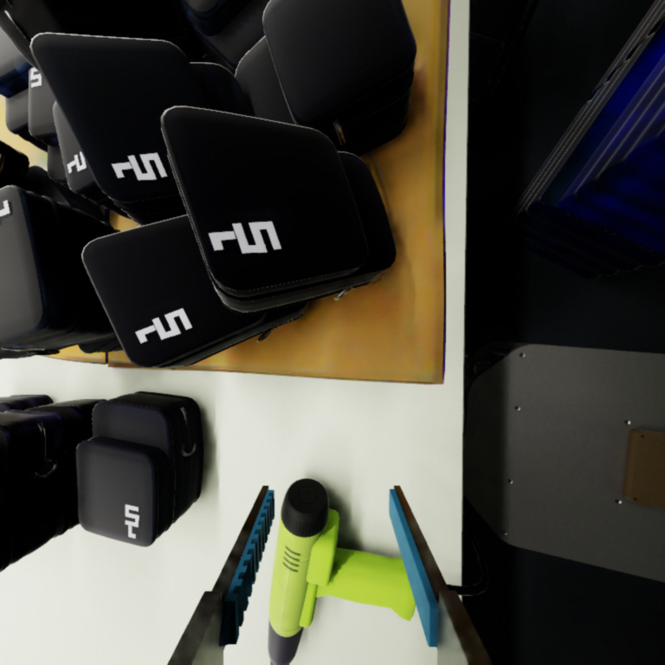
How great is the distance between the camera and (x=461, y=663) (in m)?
0.056

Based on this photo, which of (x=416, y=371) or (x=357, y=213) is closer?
(x=357, y=213)

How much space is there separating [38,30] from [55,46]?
114 mm

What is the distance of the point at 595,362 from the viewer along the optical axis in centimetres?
48.9

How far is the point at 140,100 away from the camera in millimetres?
179

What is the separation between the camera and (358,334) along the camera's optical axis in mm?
262

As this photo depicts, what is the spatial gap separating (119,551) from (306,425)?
423mm

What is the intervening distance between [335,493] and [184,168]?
1.222 ft

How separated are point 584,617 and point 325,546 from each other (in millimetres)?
1539

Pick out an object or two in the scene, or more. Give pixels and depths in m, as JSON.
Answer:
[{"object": "black case", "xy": [155, 429], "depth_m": 0.264}]

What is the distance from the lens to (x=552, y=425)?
0.508 m

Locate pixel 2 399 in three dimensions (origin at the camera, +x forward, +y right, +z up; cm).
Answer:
(35.7, -58.9, -12.0)

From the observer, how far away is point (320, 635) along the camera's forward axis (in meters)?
0.281

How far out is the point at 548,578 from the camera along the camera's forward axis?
852 mm

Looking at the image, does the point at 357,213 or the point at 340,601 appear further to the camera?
the point at 340,601

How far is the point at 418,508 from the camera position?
25.4 cm

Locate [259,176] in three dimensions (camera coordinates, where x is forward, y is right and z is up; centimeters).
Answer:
(14.9, -5.4, 11.6)

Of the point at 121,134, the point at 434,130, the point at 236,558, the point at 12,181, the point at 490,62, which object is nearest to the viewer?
the point at 236,558
